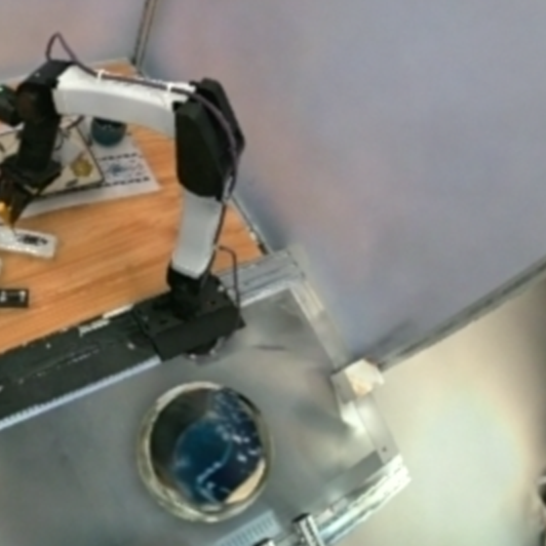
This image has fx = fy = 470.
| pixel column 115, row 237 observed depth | 92.5 centimeters |
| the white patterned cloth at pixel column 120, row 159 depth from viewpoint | 103.2 centimeters |
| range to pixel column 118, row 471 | 70.0 centimeters |
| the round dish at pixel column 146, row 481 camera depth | 67.7 centimeters |
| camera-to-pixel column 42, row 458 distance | 65.1 centimeters |
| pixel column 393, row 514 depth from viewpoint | 175.8 centimeters |
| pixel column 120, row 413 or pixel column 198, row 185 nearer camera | pixel column 198, row 185 |
